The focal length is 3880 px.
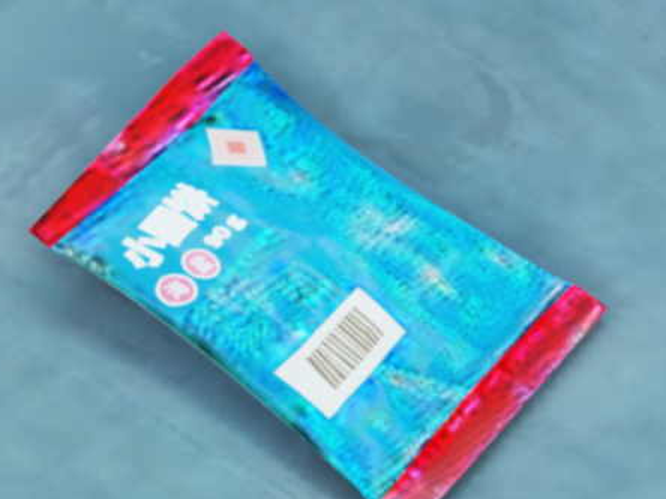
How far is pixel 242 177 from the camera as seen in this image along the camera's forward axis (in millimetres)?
1421

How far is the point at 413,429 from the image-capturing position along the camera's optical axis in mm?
1386

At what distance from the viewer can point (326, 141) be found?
143.8cm

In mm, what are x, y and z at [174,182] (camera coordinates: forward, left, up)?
(1420, 58, 25)

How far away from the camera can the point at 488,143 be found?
1.47 meters

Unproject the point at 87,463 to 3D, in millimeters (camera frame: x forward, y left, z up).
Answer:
(1393, 88, -77)

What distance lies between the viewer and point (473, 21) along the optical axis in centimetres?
150.4

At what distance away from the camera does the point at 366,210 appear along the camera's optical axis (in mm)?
1420

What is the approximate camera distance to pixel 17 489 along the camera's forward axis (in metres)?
1.39

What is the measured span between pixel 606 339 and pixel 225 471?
150mm

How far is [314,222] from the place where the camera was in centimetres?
141.1

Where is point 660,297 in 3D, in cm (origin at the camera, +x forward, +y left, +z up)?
(143.5, -12.1, -1.8)

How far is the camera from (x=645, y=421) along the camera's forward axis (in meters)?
1.41
